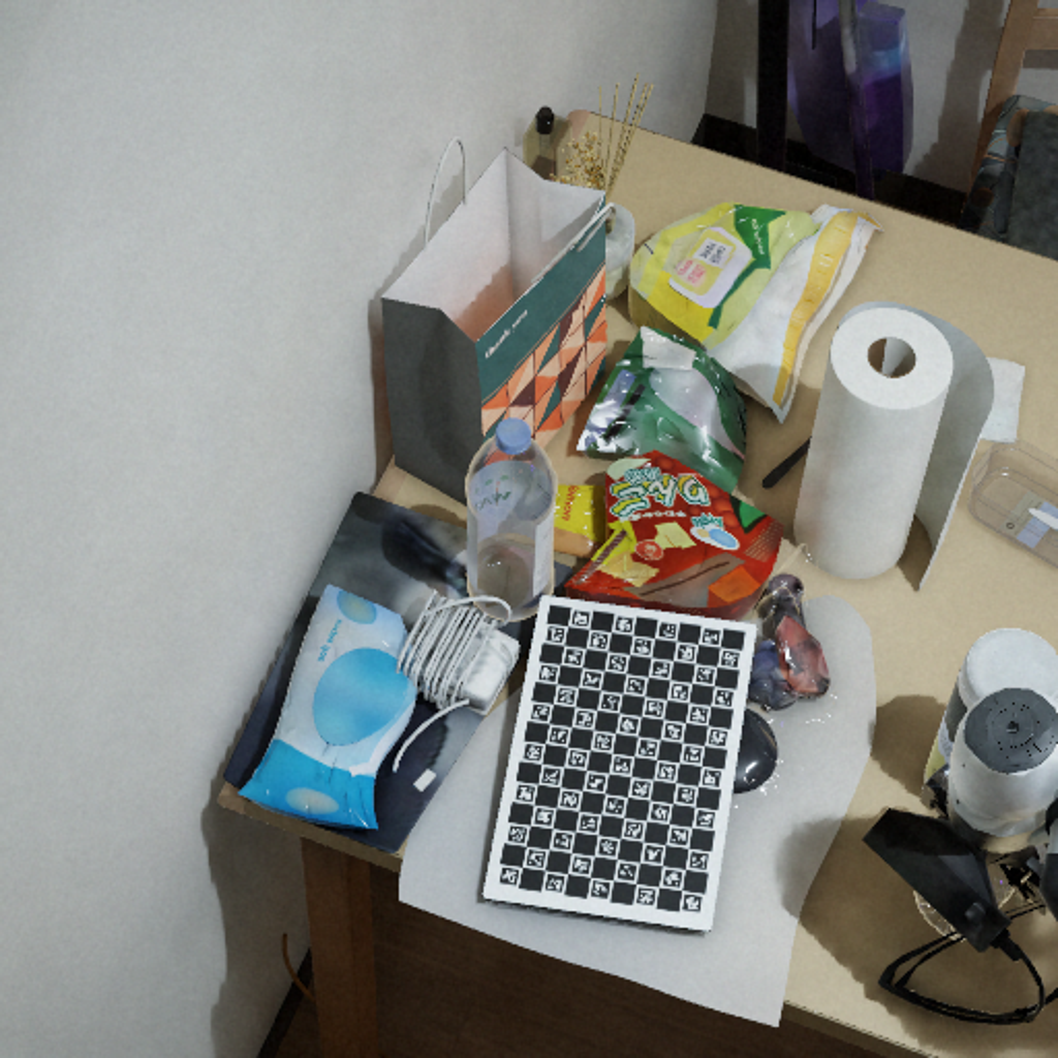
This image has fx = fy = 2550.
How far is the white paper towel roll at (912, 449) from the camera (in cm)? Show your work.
Physical size ≈ 15.0 cm
Edge pixels: (812, 428), (970, 461)
Size in pixels = √((970 − 812)² + (461 − 428)²) = 161 px
Depth = focal length × physical size ÷ size in pixels = 2550 × 15.0 ÷ 161 = 237.6 cm
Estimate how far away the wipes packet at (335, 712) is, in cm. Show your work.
Physical size ≈ 10.9 cm
Edge pixels: (287, 692), (398, 739)
Size in pixels = √((398 − 287)² + (739 − 692)²) = 121 px
Depth = focal length × physical size ÷ size in pixels = 2550 × 10.9 ÷ 121 = 229.7 cm
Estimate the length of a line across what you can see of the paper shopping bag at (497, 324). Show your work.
Physical size ≈ 32.4 cm
Edge pixels: (429, 485), (558, 182)
Size in pixels = √((558 − 429)² + (485 − 182)²) = 329 px
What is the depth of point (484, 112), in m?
2.471
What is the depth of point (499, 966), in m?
3.022
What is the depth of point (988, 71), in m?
3.415
